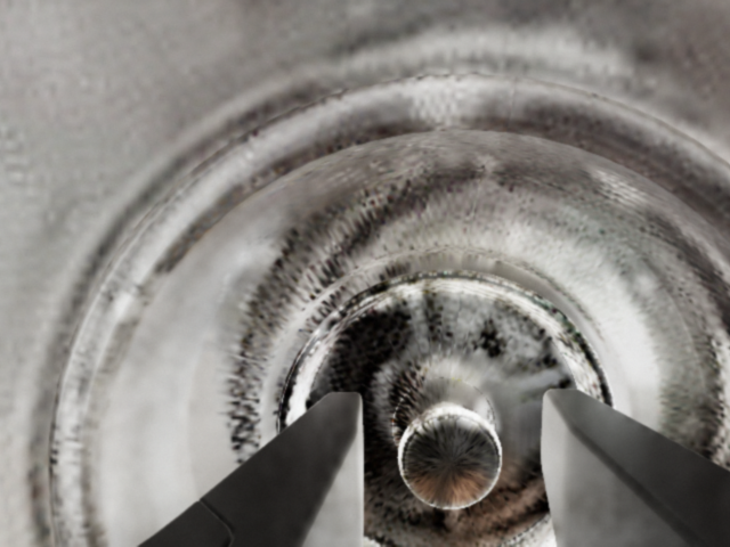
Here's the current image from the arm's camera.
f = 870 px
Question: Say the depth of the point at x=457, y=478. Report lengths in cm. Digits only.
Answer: 10.5

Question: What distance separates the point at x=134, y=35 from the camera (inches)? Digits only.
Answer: 3.4

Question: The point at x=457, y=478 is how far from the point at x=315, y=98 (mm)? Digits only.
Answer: 48

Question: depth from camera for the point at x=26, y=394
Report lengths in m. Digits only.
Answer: 0.094

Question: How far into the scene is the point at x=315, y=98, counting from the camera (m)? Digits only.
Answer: 0.089

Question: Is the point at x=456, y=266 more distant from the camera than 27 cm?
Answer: no

